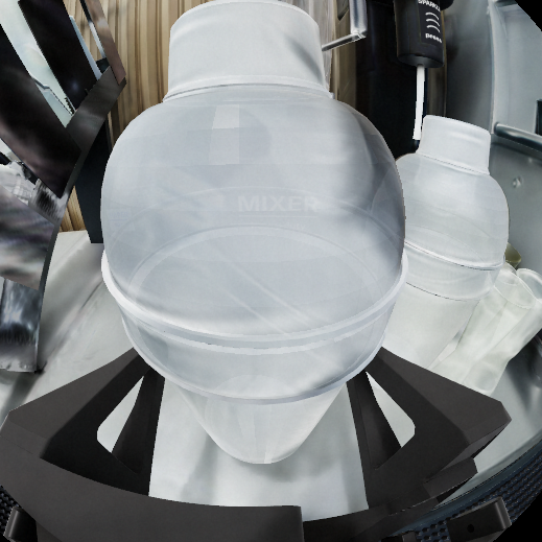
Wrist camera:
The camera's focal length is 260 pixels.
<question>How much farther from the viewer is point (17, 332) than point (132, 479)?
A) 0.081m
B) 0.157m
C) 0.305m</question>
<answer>A</answer>
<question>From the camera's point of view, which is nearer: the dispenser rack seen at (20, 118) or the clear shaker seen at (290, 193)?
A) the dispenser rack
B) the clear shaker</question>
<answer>B</answer>
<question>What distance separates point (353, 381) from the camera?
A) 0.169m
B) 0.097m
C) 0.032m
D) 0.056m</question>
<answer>B</answer>
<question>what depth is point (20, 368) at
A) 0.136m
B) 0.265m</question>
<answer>A</answer>
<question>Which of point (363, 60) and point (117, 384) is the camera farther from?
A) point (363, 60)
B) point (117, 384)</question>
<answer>A</answer>
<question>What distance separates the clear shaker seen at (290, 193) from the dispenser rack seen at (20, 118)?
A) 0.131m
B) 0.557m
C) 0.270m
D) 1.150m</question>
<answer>C</answer>
